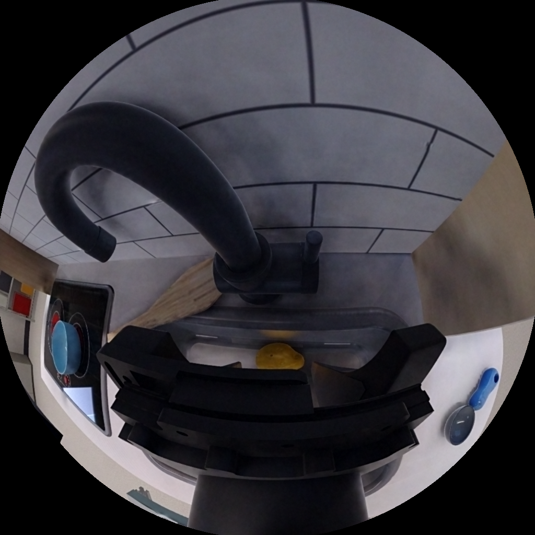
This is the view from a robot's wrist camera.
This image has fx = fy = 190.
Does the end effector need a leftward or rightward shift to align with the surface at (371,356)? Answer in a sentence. To line up with the surface at (371,356), the gripper must shift right.
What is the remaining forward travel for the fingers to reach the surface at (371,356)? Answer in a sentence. Along the tool axis, the surface at (371,356) sits beyond the tool tip by 0.6cm.
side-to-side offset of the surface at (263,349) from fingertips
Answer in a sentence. The lateral offset of the surface at (263,349) from the gripper fingertips is 1.2cm left.
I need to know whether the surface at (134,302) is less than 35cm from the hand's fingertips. Yes
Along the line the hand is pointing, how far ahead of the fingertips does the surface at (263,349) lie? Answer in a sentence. Counting only the direction the gripper points, the surface at (263,349) is ahead of the jaw tips by 1.4cm.
